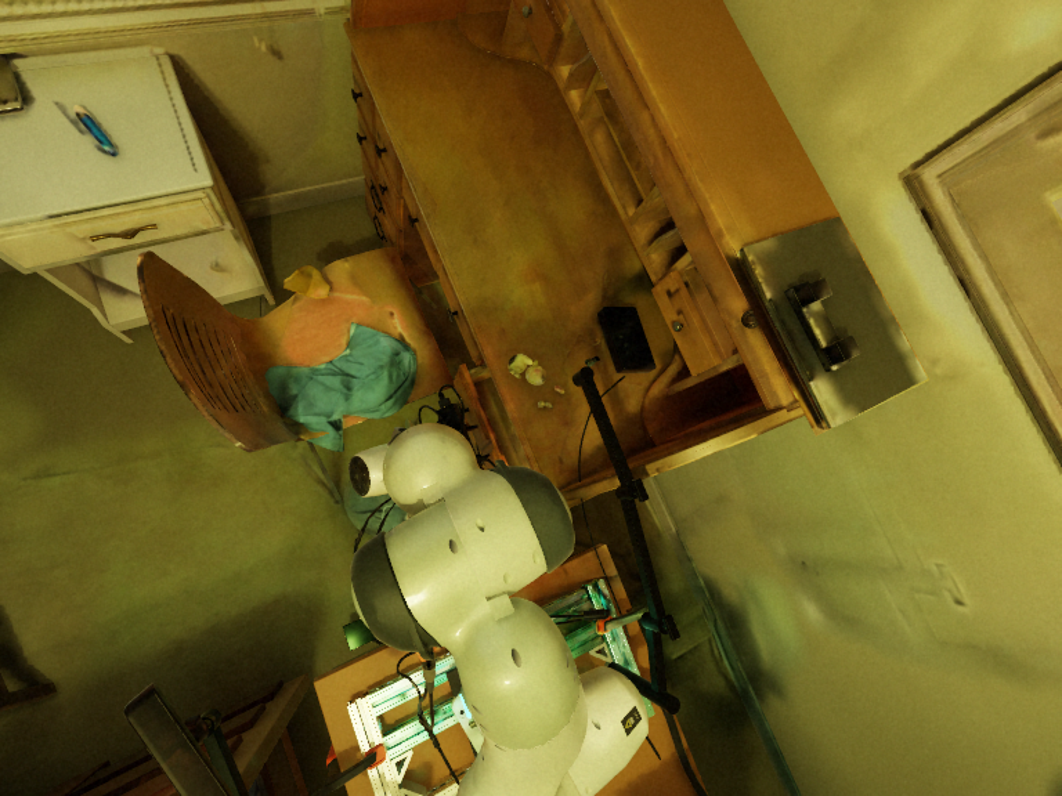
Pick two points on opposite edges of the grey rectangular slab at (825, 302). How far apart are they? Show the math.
Actual size ≈ 30.2 cm
Edges: (788, 232), (878, 403)
Size in the image = √((878 - 788)² + (403 - 232)²) = 193 px
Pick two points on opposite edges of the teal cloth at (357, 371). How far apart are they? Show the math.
Actual size ≈ 34.2 cm
Edges: (293, 419), (400, 340)
Size in the image = √((400 - 293)² + (419 - 340)²) = 133 px
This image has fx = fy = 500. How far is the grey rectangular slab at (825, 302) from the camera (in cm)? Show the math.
Distance from the camera = focal length × actual size / size in the image = 500 × 30.2 / 193 = 78.2 cm
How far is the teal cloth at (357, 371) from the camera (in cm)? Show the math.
Distance from the camera = focal length × actual size / size in the image = 500 × 34.2 / 133 = 128.6 cm
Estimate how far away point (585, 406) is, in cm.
112.9
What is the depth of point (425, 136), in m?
1.190
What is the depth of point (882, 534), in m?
1.074
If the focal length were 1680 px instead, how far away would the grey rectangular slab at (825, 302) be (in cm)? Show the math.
Distance from the camera = focal length × actual size / size in the image = 1680 × 30.2 / 193 = 262.9 cm
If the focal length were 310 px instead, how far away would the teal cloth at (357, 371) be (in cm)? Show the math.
Distance from the camera = focal length × actual size / size in the image = 310 × 34.2 / 133 = 79.7 cm
